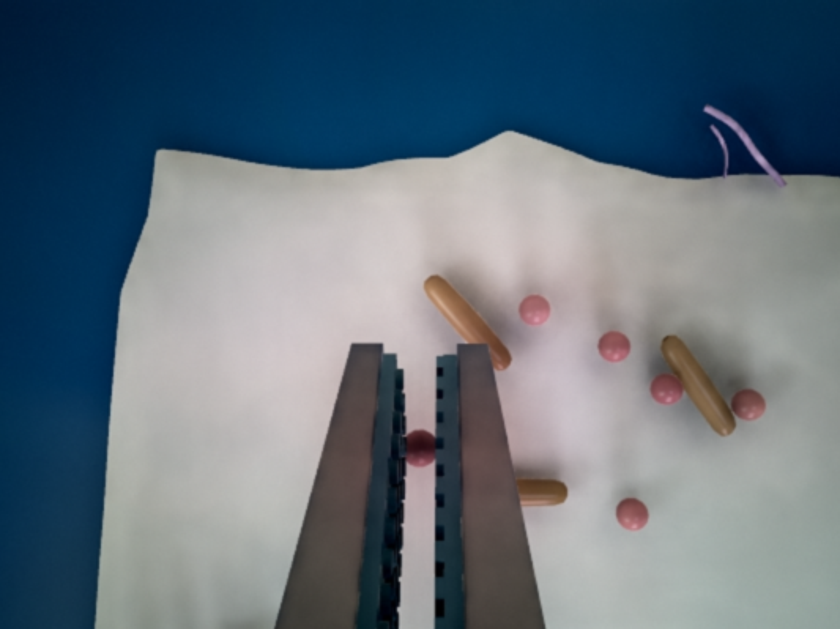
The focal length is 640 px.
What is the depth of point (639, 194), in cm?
13.0
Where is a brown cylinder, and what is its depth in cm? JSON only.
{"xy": [479, 330], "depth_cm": 12.4}
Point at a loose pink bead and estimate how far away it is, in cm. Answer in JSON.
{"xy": [746, 402], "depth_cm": 12.4}
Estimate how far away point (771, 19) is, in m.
0.132
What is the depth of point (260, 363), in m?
0.130
